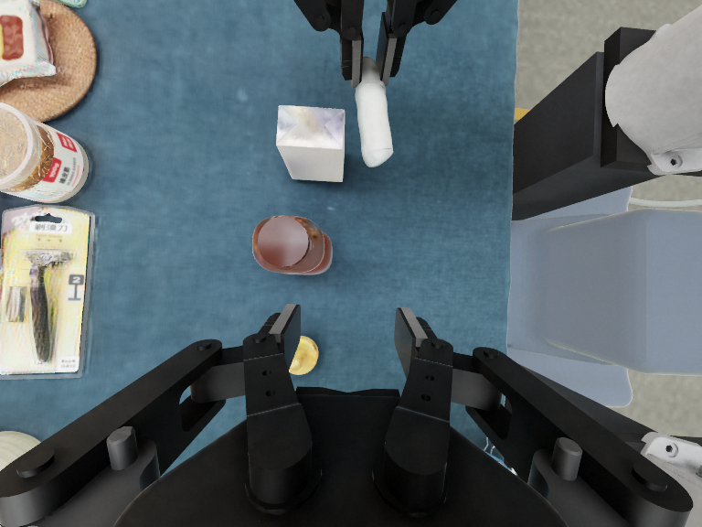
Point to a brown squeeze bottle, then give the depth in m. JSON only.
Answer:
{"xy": [296, 234], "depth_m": 0.202}

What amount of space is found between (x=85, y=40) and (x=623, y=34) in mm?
661

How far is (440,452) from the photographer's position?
0.053m

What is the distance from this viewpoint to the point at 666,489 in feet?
0.181

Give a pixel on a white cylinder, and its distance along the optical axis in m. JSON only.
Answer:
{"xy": [368, 127], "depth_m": 0.198}

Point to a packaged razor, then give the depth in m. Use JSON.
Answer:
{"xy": [37, 282], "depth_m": 0.305}

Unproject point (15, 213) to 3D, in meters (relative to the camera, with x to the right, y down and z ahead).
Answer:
(-0.394, -0.058, 0.326)

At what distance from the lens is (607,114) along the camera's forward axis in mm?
354

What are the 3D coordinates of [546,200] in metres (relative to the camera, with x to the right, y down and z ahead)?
(0.386, -0.124, 0.550)

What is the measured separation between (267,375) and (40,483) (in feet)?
0.146

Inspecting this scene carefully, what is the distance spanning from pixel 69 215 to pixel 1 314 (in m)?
0.135

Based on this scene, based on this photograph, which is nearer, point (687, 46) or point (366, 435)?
point (366, 435)

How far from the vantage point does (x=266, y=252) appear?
20.1 cm

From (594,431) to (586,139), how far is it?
44.5cm

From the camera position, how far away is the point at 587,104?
1.227ft

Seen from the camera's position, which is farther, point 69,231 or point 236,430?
point 69,231

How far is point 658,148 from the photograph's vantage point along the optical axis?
1.071ft

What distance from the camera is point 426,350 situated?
4.09 inches

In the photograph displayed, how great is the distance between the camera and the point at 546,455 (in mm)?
71

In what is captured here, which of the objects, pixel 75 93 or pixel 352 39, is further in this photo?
pixel 75 93
